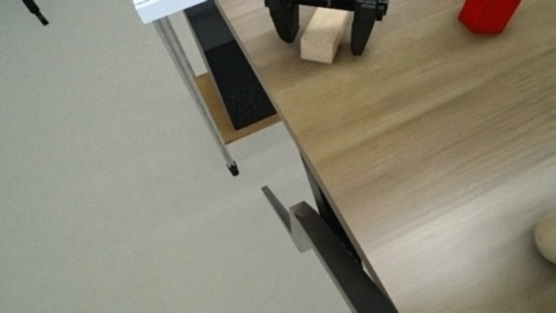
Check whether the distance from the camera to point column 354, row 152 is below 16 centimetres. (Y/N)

N

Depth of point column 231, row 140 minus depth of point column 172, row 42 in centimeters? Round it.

34

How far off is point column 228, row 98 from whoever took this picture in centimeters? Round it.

81

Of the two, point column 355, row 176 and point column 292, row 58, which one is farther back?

point column 292, row 58

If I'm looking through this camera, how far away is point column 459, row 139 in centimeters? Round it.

24

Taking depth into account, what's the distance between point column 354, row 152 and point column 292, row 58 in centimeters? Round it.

11

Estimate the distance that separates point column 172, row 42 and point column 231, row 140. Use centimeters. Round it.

38

